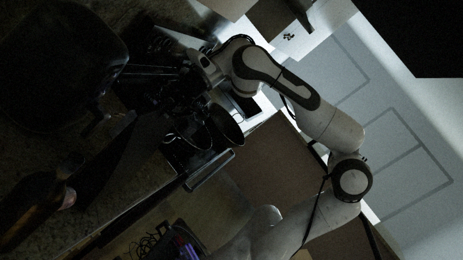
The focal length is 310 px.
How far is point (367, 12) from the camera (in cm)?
23.3
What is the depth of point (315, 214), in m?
0.871
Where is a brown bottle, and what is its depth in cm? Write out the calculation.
Location: (16, 219)
Edges: (11, 188), (43, 222)
Apparent span = sqrt((43 - 11)^2 + (222 - 188)^2) = 47 px
Real span: about 8.9 cm
Depth = focal length * real span / apparent span = 310 * 8.9 / 47 = 58.7 cm
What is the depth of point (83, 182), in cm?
81.9
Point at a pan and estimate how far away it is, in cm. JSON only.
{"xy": [218, 123], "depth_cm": 194.2}
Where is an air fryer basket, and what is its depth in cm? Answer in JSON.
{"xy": [67, 116], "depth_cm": 87.2}
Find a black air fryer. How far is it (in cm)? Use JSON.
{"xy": [44, 64], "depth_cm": 77.5}
